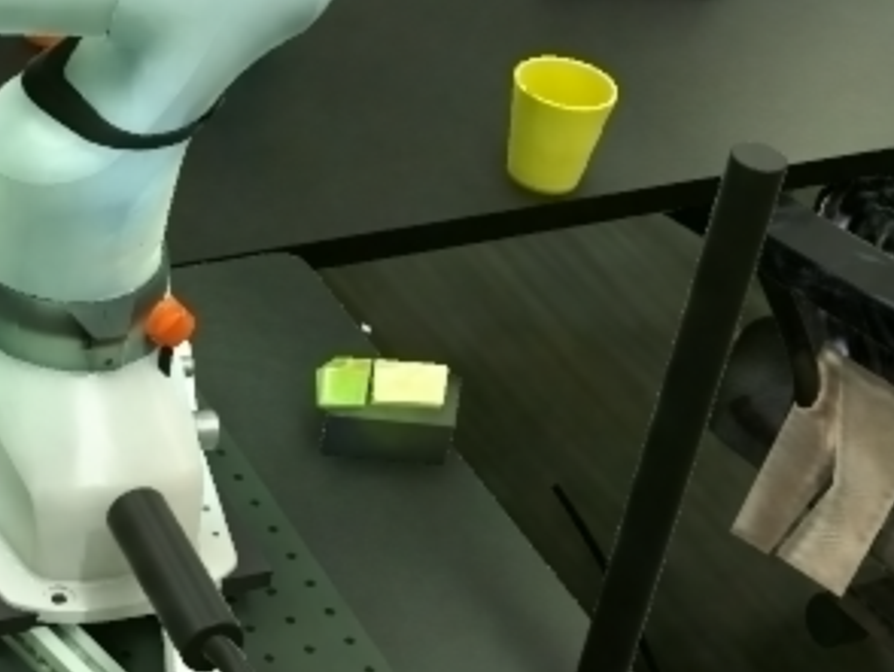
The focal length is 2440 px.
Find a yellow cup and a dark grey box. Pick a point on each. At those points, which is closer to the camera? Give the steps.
Yellow cup: pixel (557, 92), depth ≈ 188.4 cm
Dark grey box: pixel (408, 445), depth ≈ 152.8 cm
Comparison: 152.8 < 188.4
Closer: dark grey box
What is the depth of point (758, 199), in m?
1.157
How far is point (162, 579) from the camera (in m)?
1.235
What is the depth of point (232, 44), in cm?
124.1
